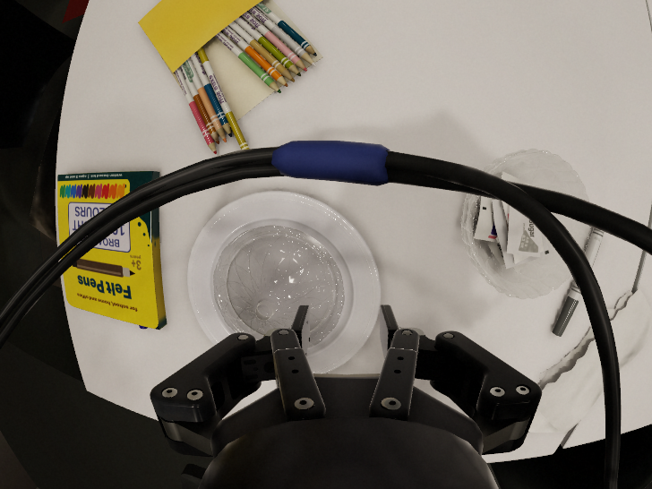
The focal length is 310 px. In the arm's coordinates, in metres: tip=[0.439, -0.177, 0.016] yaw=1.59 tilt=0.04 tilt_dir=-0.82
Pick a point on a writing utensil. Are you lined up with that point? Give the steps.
Writing utensil: at (250, 41)
Spot straight below the gripper: (347, 272)
Error right in the image: about -0.089 m
Error up in the image: about 0.216 m
Image right, in the arm's axes = (cos(yaw), sin(yaw)) = (cos(1.59), sin(1.59)) = (-0.019, 1.000)
Image up, in the arm's axes = (-sin(yaw), cos(yaw)) = (-1.000, -0.019)
Move = error right * image right + error up * image up = -0.089 * (-0.019, 1.000) + 0.216 * (-1.000, -0.019) = (-0.214, -0.093) m
Goal = tip + move = (0.439, -0.177) + (-0.214, -0.093) = (0.225, -0.270) m
Distance to move = sqrt((-0.214)^2 + (-0.093)^2) = 0.233 m
Lined up (within 0.02 m)? 0.233 >= 0.02, so no
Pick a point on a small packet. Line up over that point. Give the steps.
Small packet: at (497, 212)
Spot straight below the gripper: (347, 272)
Error right in the image: about 0.128 m
Error up in the image: about 0.060 m
Image right, in the arm's axes = (cos(yaw), sin(yaw)) = (cos(1.59), sin(1.59)) = (-0.019, 1.000)
Image up, in the arm's axes = (-sin(yaw), cos(yaw)) = (-1.000, -0.019)
Move = error right * image right + error up * image up = 0.128 * (-0.019, 1.000) + 0.060 * (-1.000, -0.019) = (-0.062, 0.127) m
Goal = tip + move = (0.439, -0.177) + (-0.062, 0.127) = (0.377, -0.050) m
Distance to move = sqrt((-0.062)^2 + 0.127^2) = 0.141 m
Lined up before the move (within 0.02 m)? 0.141 >= 0.02, so no
